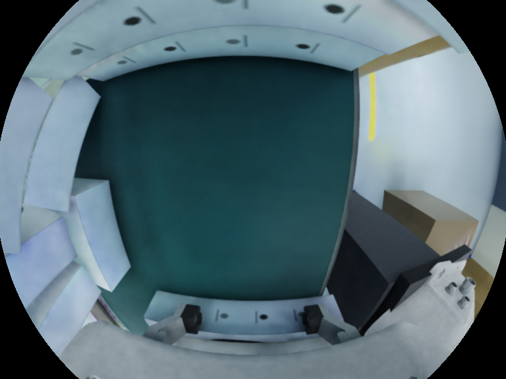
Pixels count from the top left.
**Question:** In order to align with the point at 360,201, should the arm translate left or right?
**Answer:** right

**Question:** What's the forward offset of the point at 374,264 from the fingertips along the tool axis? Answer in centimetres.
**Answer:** around 6.2 centimetres

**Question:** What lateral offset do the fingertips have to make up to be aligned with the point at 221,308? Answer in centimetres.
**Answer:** left: 2.5 centimetres

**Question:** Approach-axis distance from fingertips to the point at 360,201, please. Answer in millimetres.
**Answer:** around 275 millimetres

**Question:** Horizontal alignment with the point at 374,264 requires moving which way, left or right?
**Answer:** right

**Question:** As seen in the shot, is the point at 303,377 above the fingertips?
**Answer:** no

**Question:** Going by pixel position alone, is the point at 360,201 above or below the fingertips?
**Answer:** above

